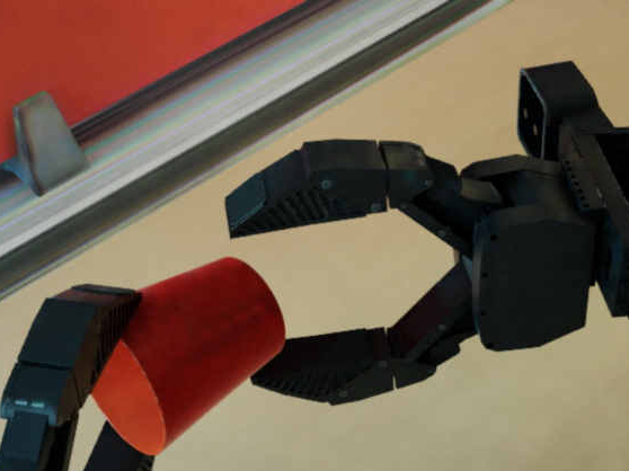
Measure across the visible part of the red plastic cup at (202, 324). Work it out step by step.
Physical span ≈ 10.5 cm
Edge pixels: (101, 411), (261, 276)
Span in pixels = √((261 - 101)² + (411 - 276)²) = 209 px
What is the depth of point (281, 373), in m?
0.631
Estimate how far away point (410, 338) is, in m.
0.633
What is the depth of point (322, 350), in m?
0.641
